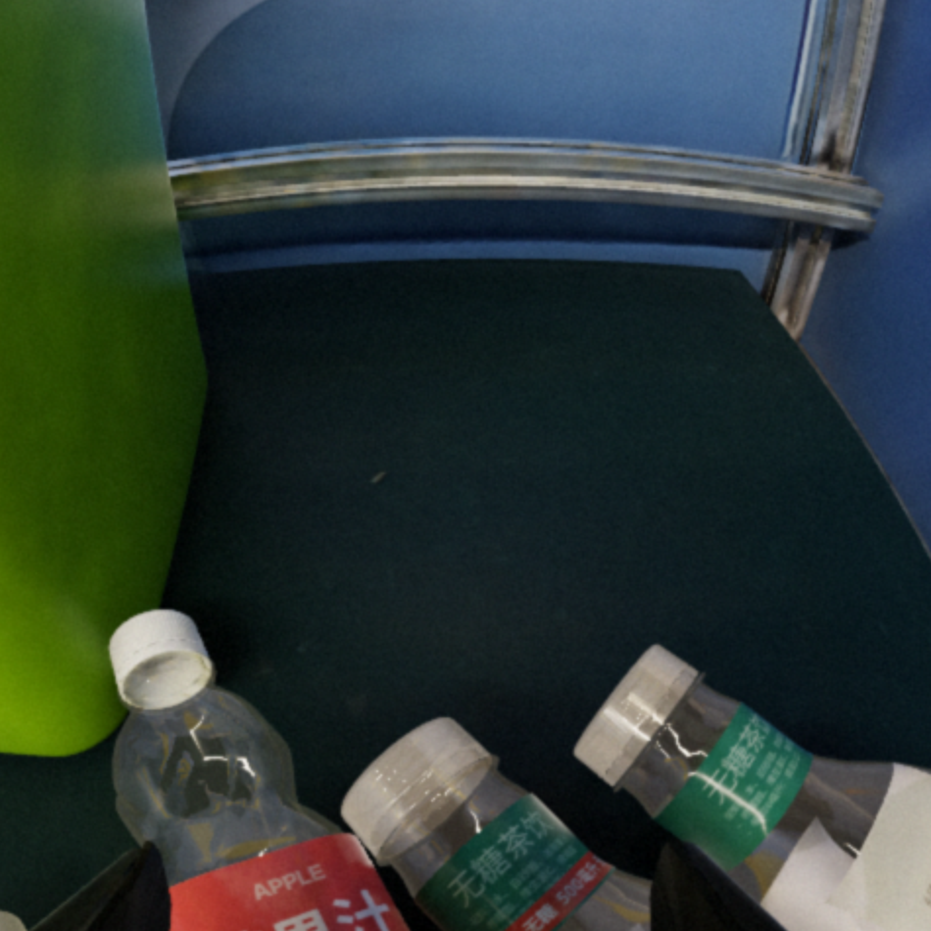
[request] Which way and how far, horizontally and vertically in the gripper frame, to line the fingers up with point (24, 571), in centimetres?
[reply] 9.7 cm left and 1.7 cm up
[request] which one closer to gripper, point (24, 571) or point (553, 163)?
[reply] point (24, 571)
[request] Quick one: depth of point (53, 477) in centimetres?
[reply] around 16.4 cm
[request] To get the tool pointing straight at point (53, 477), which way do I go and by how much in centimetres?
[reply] 9.5 cm left and 3.5 cm up
